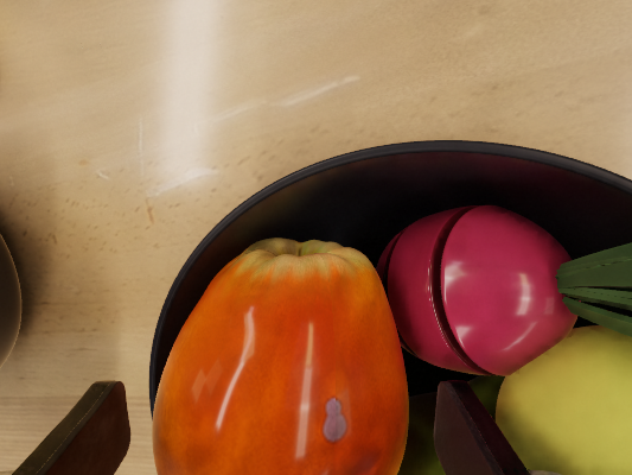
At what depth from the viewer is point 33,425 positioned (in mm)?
237

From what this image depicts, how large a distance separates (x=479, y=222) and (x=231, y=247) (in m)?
0.074

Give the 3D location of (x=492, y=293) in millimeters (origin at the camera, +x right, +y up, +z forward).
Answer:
(43, -14, 90)

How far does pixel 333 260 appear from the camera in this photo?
95 mm

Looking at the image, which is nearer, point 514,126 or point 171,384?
point 171,384

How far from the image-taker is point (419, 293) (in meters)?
0.101

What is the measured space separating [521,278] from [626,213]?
1.07 inches

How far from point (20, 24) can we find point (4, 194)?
90 millimetres

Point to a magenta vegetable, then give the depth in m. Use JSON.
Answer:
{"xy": [497, 252], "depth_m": 0.092}

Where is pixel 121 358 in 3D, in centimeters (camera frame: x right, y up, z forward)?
(-11.2, -7.0, 20.6)

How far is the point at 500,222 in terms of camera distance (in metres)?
0.099

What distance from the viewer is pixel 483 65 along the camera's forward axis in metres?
0.134

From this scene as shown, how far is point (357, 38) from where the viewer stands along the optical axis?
141 mm

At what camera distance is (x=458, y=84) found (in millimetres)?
137

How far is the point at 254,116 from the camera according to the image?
157mm

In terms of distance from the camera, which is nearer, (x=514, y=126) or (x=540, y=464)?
(x=540, y=464)

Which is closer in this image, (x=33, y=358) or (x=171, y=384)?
(x=171, y=384)

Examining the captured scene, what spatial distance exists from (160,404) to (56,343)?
169 millimetres
